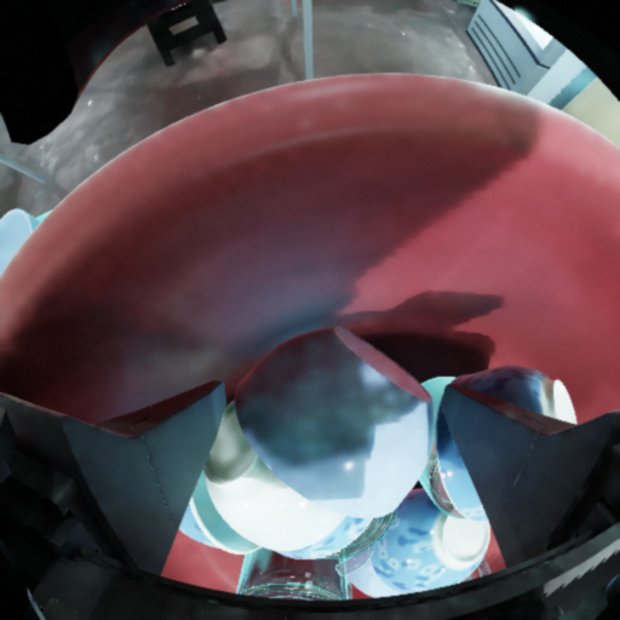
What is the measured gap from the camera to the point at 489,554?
176 mm

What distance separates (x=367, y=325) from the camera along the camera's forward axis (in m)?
0.157

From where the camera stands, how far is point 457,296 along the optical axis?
115 mm

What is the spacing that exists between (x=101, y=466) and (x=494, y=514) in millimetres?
104

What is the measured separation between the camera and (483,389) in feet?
0.360

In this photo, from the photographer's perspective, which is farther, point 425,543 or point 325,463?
point 425,543

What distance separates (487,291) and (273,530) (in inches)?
4.92

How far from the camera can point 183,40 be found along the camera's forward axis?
802mm

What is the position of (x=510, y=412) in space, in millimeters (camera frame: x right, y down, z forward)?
(59, 30, 70)

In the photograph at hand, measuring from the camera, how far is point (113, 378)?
7.9 centimetres

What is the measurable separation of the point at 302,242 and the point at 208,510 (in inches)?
7.11

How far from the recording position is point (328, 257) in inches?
2.88

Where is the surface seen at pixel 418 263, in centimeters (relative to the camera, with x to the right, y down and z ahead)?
(3.3, -1.4, 8.6)

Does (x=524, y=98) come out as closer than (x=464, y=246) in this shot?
Yes

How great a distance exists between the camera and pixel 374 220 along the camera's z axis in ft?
0.199

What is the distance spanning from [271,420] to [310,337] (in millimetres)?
39

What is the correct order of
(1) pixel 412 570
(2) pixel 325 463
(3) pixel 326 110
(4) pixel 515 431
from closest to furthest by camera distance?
(3) pixel 326 110, (4) pixel 515 431, (2) pixel 325 463, (1) pixel 412 570
